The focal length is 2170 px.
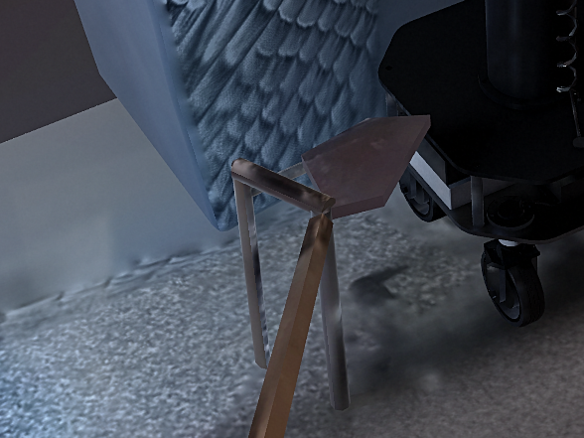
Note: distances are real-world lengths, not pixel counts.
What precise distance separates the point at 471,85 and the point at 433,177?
177mm

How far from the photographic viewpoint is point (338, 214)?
355.7cm

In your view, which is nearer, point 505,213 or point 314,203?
point 314,203

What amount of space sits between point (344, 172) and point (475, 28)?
53.1 cm

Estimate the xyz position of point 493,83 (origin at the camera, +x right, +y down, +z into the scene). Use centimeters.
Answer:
(35.6, -23.9, 384.0)

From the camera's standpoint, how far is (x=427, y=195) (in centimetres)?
412.6

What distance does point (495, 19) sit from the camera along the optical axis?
3.729 m

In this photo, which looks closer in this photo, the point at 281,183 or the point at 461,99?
the point at 281,183

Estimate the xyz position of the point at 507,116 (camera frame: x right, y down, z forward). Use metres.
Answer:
(0.376, -0.179, 3.796)

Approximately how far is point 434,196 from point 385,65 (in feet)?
0.853

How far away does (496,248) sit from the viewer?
12.709ft

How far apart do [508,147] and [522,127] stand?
5.8cm

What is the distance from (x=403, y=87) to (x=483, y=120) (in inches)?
6.73

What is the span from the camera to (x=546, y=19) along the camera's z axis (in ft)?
12.106

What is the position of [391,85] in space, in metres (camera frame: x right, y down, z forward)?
(0.179, -0.239, 3.886)

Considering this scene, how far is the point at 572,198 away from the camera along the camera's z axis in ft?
12.571

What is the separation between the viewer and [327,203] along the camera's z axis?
11.582ft

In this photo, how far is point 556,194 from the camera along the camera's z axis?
12.564 ft

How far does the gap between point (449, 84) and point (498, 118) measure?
12.9cm

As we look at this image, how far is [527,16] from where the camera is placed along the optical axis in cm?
368.3
